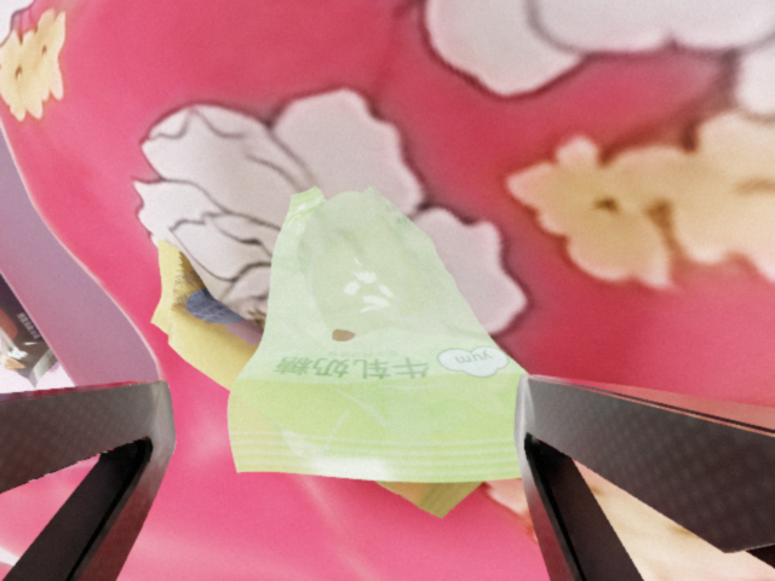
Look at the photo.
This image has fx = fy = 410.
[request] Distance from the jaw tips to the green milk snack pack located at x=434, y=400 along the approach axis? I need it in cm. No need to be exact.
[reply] 2cm
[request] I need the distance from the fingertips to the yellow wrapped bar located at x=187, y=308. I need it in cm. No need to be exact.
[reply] 7cm
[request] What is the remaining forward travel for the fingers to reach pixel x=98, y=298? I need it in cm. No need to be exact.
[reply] 9cm
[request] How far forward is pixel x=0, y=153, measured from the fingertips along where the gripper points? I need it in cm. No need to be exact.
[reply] 8cm
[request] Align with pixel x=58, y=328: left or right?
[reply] left
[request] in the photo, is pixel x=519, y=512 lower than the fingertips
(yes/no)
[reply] yes
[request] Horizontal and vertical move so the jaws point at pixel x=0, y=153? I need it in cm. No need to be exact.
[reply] left by 13cm; up by 5cm
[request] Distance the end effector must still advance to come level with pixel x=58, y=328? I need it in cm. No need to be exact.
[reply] 7cm
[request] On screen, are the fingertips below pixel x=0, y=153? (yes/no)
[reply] yes
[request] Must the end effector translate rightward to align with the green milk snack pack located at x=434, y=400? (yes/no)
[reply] yes
